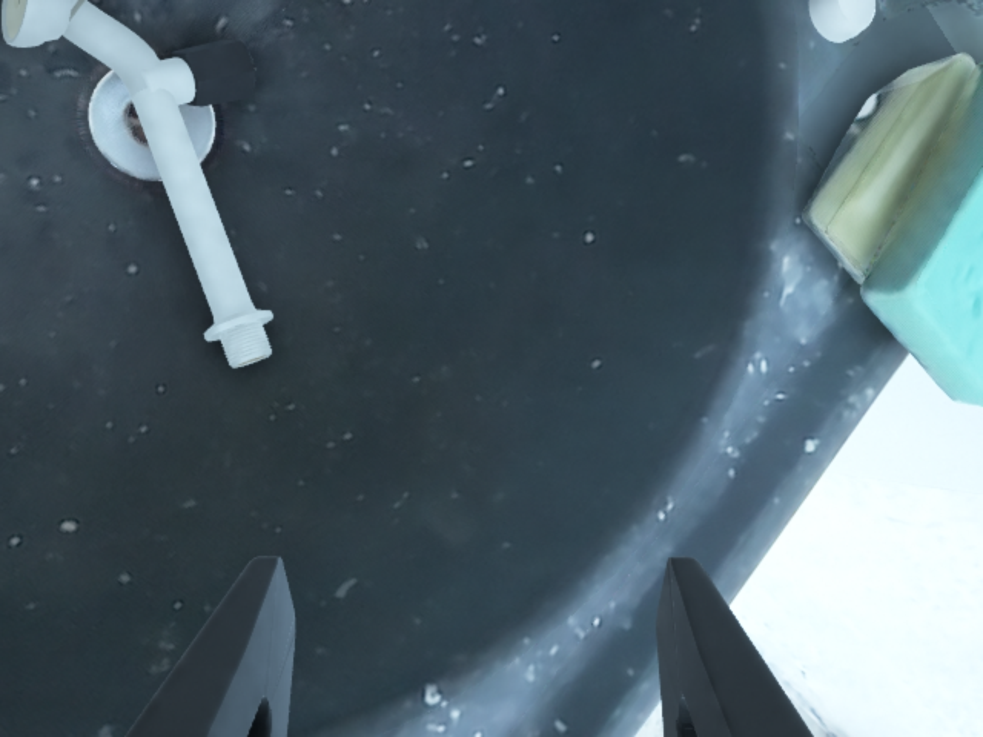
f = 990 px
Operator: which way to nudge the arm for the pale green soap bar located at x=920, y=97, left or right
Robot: right
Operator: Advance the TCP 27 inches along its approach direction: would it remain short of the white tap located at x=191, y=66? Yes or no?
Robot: no
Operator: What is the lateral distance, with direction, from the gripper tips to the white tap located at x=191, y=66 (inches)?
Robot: 5.5 left
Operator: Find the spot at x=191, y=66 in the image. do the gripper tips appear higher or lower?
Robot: lower
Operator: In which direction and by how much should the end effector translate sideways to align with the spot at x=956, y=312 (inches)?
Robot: 6.4 right
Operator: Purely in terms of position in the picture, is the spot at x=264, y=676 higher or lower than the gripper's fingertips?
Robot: lower
